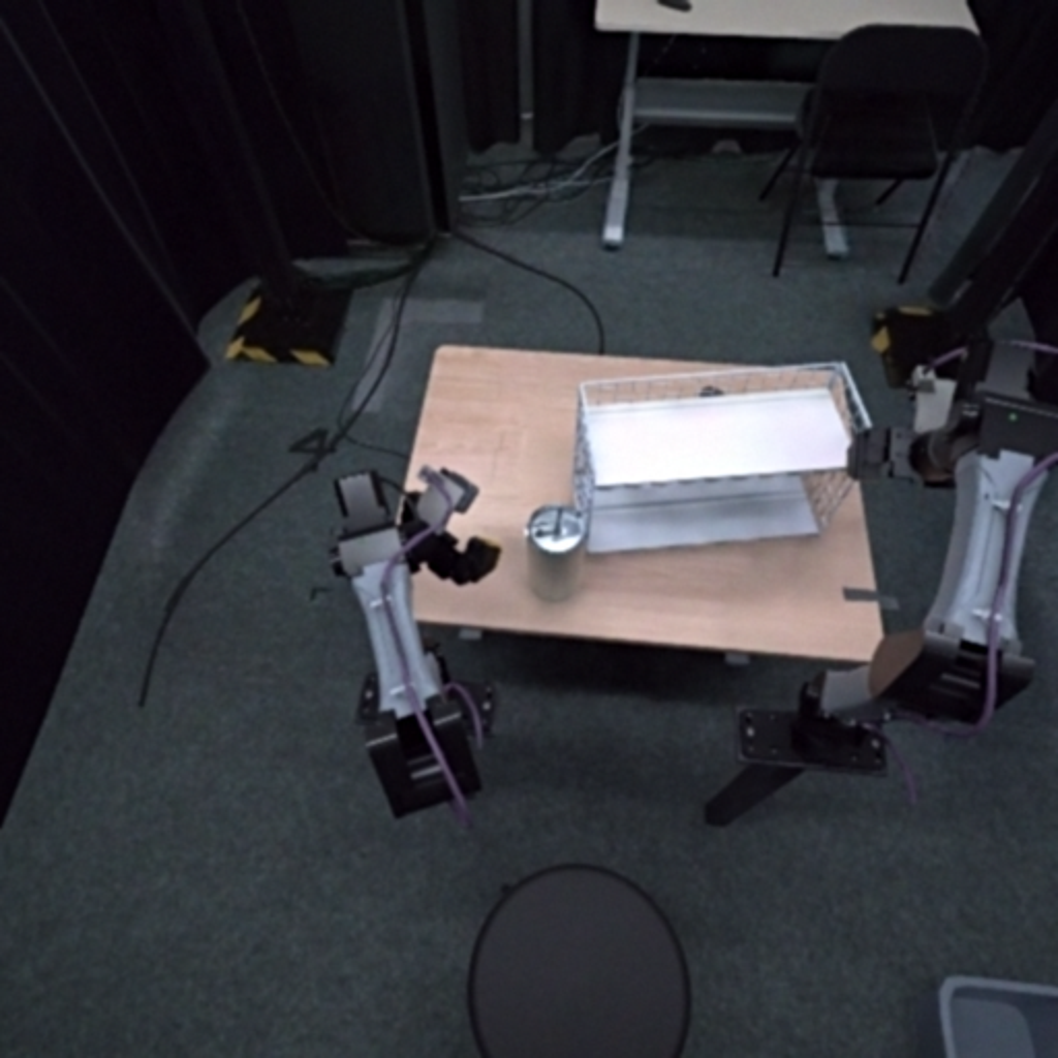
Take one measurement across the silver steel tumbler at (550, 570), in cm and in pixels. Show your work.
True span: about 8.1 cm
Endpoints: (527, 569), (580, 573)
Apparent span = sqrt((580 - 527)^2 + (573 - 569)^2) = 53 px
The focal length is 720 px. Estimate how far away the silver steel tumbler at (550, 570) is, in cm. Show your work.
Depth = focal length * true span / apparent span = 720 * 8.1 / 53 = 110.0 cm
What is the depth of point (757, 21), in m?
1.956
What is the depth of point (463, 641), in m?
1.832
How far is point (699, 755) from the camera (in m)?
1.682
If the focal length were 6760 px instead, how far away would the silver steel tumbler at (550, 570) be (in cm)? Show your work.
Depth = focal length * true span / apparent span = 6760 * 8.1 / 53 = 1033.1 cm
